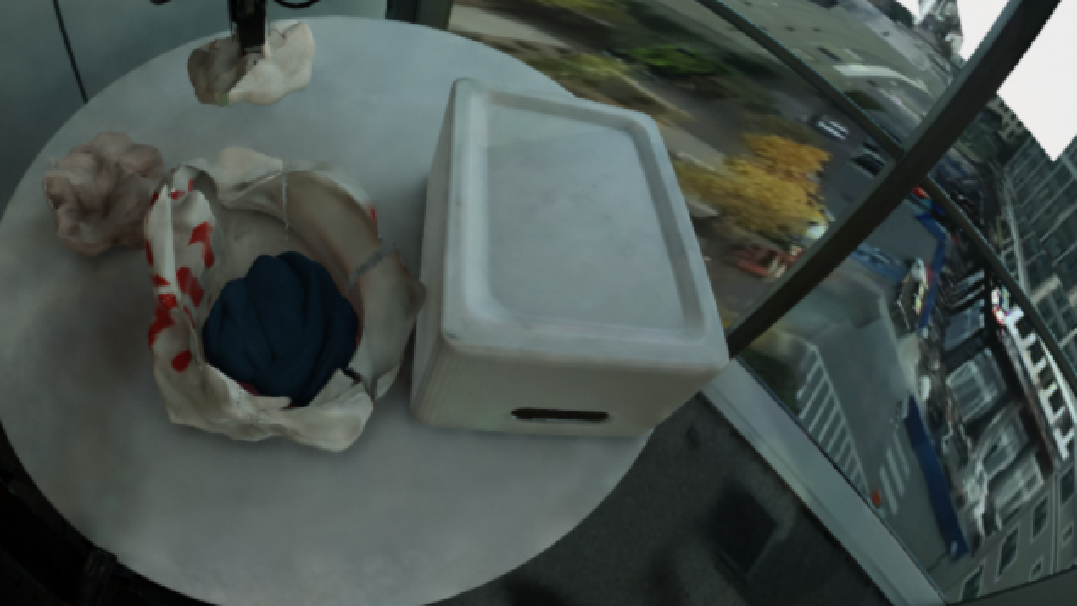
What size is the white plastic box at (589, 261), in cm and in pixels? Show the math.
Real span ≈ 28.5 cm
Endpoints: (422, 249), (706, 271)
Span in pixels = √((706 - 422)² + (271 - 249)²) = 285 px
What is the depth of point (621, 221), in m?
0.504
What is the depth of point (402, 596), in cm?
40.7
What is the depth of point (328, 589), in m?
0.397
